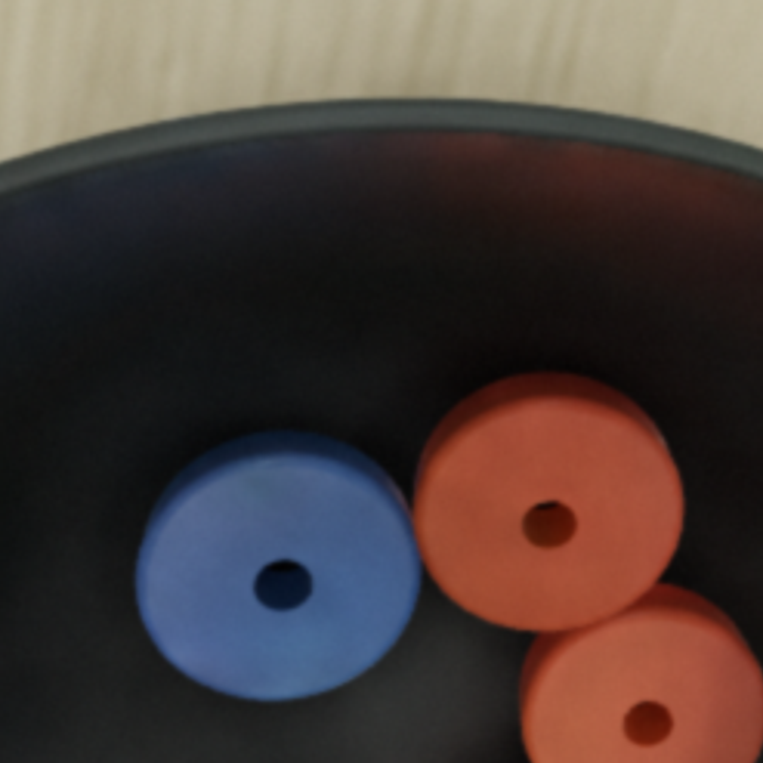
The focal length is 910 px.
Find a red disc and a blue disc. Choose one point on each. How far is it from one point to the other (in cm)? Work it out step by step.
Red disc: pixel (693, 693), depth ≈ 13.1 cm
Blue disc: pixel (362, 597), depth ≈ 12.3 cm
Offset across the image ≈ 4.9 cm
Depth offset = 13.1 - 12.3 = 0.8 cm
Straight-line distance = sqrt(offset across the image^2 + depth offset^2) = sqrt(4.9^2 + 0.8^2) = 5.0 cm
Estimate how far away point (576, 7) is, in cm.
12.0
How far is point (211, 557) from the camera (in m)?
0.116
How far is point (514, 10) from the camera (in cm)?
11.9
